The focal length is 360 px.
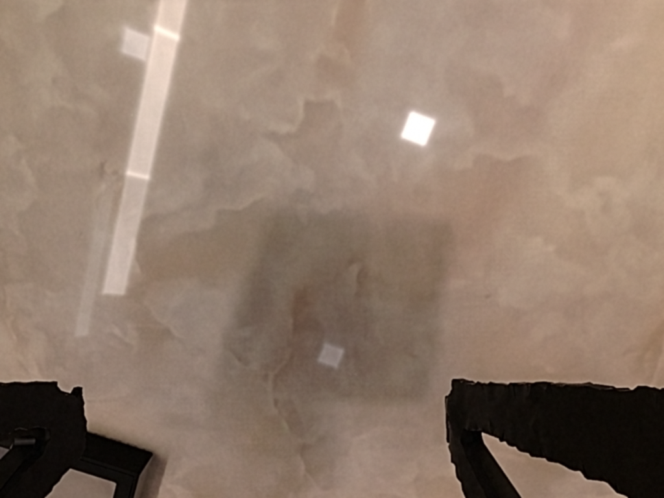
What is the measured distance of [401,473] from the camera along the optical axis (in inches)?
5.83

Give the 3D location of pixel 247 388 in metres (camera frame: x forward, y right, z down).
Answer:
(0.140, -0.033, 0.055)

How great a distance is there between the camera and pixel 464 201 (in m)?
0.118

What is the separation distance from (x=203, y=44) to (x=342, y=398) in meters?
0.131

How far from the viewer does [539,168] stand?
0.114 m

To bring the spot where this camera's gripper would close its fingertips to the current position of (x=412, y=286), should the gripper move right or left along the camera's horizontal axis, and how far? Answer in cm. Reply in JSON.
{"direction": "right", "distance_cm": 4.6}

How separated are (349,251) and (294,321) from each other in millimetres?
34

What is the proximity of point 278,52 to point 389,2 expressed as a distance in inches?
1.38

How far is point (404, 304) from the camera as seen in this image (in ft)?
0.421

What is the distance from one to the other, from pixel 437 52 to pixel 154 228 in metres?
0.108

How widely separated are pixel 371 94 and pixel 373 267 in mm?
56

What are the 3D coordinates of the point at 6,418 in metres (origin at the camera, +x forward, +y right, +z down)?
(0.071, -0.064, 0.033)

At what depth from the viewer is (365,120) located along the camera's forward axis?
0.112 m

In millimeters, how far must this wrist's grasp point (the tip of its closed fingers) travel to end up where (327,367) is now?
47

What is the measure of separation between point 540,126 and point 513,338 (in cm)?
7.3

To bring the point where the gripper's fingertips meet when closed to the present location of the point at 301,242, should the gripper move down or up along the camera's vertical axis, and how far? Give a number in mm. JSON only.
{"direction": "up", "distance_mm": 45}

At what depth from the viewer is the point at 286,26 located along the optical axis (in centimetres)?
10.6

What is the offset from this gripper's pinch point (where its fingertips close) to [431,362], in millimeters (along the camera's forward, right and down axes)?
(42, 55, 0)

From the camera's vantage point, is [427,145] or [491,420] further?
[427,145]

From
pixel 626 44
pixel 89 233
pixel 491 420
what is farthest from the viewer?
pixel 89 233

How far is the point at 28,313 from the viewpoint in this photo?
0.445 ft

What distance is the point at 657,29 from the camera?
0.337 feet

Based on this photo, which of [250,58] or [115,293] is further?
[115,293]

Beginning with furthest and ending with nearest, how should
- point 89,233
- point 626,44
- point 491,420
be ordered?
1. point 89,233
2. point 626,44
3. point 491,420

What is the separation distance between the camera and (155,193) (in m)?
0.121

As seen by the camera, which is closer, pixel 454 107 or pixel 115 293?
pixel 454 107

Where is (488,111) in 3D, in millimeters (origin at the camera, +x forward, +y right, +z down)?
(110, 48, -42)
